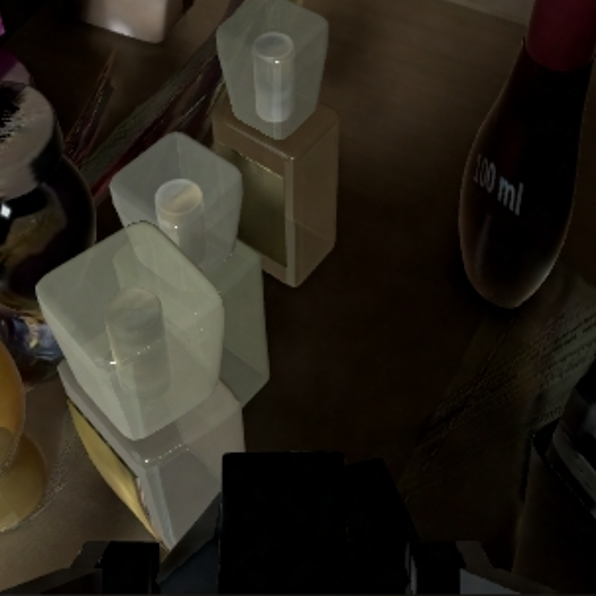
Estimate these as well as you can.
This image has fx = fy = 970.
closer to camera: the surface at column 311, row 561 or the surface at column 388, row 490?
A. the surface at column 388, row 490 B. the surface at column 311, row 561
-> B. the surface at column 311, row 561
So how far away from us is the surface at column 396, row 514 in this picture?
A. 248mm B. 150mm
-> A. 248mm
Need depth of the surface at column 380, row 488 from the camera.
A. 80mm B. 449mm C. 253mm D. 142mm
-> C. 253mm
